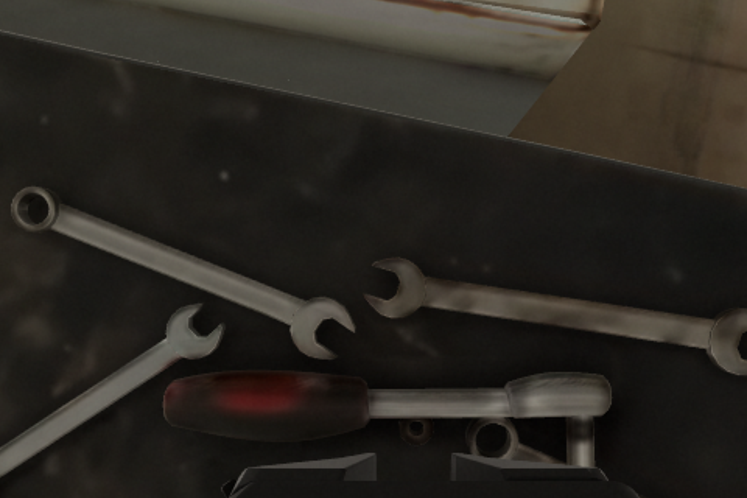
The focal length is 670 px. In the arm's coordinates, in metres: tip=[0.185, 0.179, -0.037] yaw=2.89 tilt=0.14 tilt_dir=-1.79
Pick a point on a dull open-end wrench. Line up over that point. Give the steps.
Dull open-end wrench: pixel (725, 327)
Where the gripper would land: (411, 444)
Gap right in the picture ≈ 0.105 m
Gap up in the picture ≈ 0.040 m
Picture right, in the arm's axes = (cos(yaw), sin(yaw)) = (cos(2.89), sin(2.89)) = (-0.969, 0.249)
Picture up, in the arm's axes = (-sin(yaw), cos(yaw)) = (-0.249, -0.969)
Move = gap right × picture right + gap up × picture up = 0.105 × (-0.969, 0.249) + 0.040 × (-0.249, -0.969) = (-0.112, -0.013) m
Target = tip + move = (0.185, 0.179) + (-0.112, -0.013) = (0.073, 0.166) m
Distance to move = √((-0.112)² + (-0.013)²) = 0.113 m
Already lined up (within 0.02 m)? 0.113 ≥ 0.02, so no
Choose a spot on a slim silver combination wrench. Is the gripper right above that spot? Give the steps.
Slim silver combination wrench: pixel (114, 235)
Where the gripper would land: (411, 444)
Gap right in the picture ≈ -0.099 m
Gap up in the picture ≈ 0.072 m
Picture right, in the arm's axes = (cos(yaw), sin(yaw)) = (cos(2.89), sin(2.89)) = (-0.969, 0.249)
Picture up, in the arm's axes = (-sin(yaw), cos(yaw)) = (-0.249, -0.969)
Move = gap right × picture right + gap up × picture up = -0.099 × (-0.969, 0.249) + 0.072 × (-0.249, -0.969) = (0.078, -0.094) m
Target = tip + move = (0.185, 0.179) + (0.078, -0.094) = (0.263, 0.085) m
Distance to move = √(0.078² + (-0.094)²) = 0.122 m
Lined up (within 0.02 m)? 0.122 ≥ 0.02, so no
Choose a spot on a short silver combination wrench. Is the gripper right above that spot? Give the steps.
Short silver combination wrench: pixel (171, 346)
Where the gripper would land: (411, 444)
Gap right in the picture ≈ -0.080 m
Gap up in the picture ≈ 0.034 m
Picture right, in the arm's axes = (cos(yaw), sin(yaw)) = (cos(2.89), sin(2.89)) = (-0.969, 0.249)
Picture up, in the arm's axes = (-sin(yaw), cos(yaw)) = (-0.249, -0.969)
Move = gap right × picture right + gap up × picture up = -0.080 × (-0.969, 0.249) + 0.034 × (-0.249, -0.969) = (0.069, -0.053) m
Target = tip + move = (0.185, 0.179) + (0.069, -0.053) = (0.254, 0.126) m
Distance to move = √(0.069² + (-0.053)²) = 0.087 m
Lined up (within 0.02 m)? 0.087 ≥ 0.02, so no
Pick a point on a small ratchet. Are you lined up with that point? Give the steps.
Small ratchet: pixel (210, 402)
Where the gripper would land: (411, 444)
Gap right in the picture ≈ -0.062 m
Gap up in the picture ≈ 0.019 m
Picture right, in the arm's axes = (cos(yaw), sin(yaw)) = (cos(2.89), sin(2.89)) = (-0.969, 0.249)
Picture up, in the arm's axes = (-sin(yaw), cos(yaw)) = (-0.249, -0.969)
Move = gap right × picture right + gap up × picture up = -0.062 × (-0.969, 0.249) + 0.019 × (-0.249, -0.969) = (0.055, -0.034) m
Target = tip + move = (0.185, 0.179) + (0.055, -0.034) = (0.240, 0.145) m
Distance to move = √(0.055² + (-0.034)²) = 0.065 m
Lined up (within 0.02 m)? 0.065 ≥ 0.02, so no
